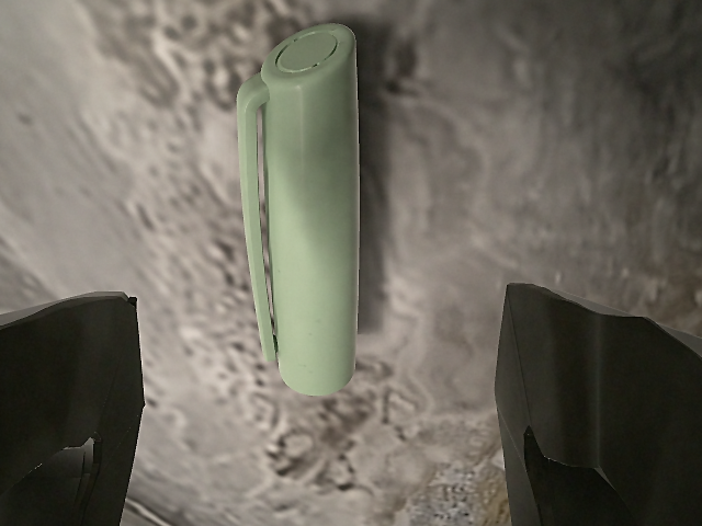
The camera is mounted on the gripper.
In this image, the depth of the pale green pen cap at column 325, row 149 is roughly 0.099 m.
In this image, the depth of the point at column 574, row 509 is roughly 0.065 m.
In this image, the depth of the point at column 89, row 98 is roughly 0.108 m.
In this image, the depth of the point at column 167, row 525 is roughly 0.180 m.
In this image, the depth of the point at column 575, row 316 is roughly 0.056 m.
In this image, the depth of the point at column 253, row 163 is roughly 0.102 m.
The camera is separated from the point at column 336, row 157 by 0.100 m.
